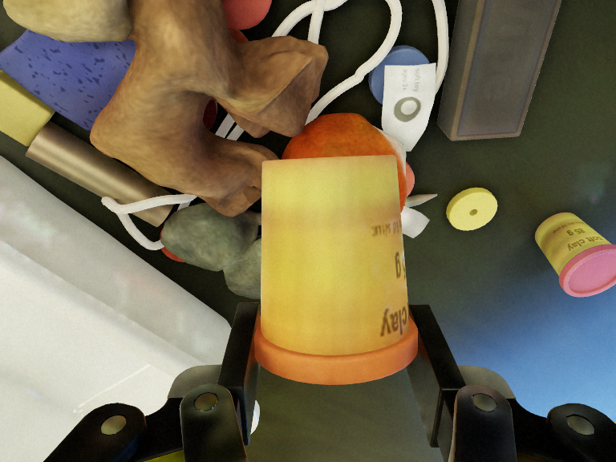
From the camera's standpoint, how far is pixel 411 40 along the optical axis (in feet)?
0.87

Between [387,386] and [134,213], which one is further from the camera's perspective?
[387,386]

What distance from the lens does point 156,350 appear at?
26.5cm

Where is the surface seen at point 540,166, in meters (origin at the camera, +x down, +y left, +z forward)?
(-0.051, -0.182, 0.334)

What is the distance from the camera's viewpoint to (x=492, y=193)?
1.136ft

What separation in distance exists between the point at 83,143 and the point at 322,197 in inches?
8.87

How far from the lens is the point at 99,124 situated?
225mm

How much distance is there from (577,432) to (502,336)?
419 mm

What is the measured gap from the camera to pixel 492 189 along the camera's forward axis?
34.4cm

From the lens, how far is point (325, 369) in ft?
0.36

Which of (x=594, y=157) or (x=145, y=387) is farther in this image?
(x=145, y=387)

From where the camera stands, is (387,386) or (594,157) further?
(387,386)

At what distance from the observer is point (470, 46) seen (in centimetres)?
24.4

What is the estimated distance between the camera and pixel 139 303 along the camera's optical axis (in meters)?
0.30

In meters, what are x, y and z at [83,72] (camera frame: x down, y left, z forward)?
(-0.091, 0.128, 0.244)

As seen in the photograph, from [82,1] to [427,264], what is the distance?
319 millimetres

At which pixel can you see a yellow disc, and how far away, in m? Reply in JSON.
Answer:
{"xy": [470, 215], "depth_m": 0.346}

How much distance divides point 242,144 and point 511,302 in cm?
32.7
